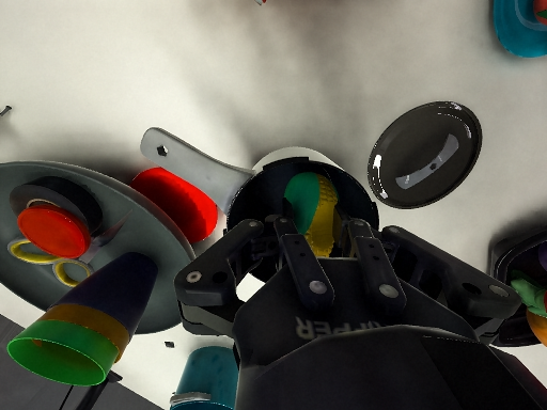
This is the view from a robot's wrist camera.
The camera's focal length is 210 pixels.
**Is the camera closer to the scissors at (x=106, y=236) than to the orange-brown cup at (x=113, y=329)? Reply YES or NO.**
NO

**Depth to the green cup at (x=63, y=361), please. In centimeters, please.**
approximately 19.9 centimeters

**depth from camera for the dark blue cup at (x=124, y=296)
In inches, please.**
approximately 8.1 inches

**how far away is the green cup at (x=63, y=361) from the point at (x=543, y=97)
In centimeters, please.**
approximately 51.4 centimeters

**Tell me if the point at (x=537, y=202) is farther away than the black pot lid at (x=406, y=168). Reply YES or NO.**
YES

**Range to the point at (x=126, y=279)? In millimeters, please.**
approximately 217 millimeters

